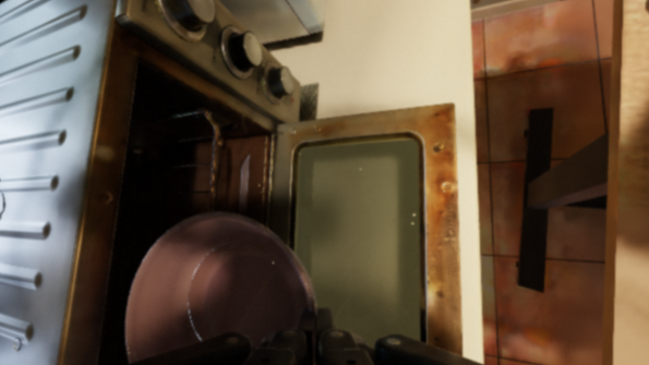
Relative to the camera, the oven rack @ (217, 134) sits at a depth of 27.1 cm.
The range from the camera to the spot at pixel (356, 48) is 39.8 cm.
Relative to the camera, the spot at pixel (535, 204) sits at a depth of 87.9 cm.
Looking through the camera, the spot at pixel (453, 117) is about 26.9 cm away.
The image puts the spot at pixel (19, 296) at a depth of 16.9 cm.
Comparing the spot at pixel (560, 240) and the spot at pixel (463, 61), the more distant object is the spot at pixel (560, 240).
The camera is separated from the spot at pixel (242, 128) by 32.4 cm.
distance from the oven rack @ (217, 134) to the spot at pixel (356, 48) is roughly 23.6 cm
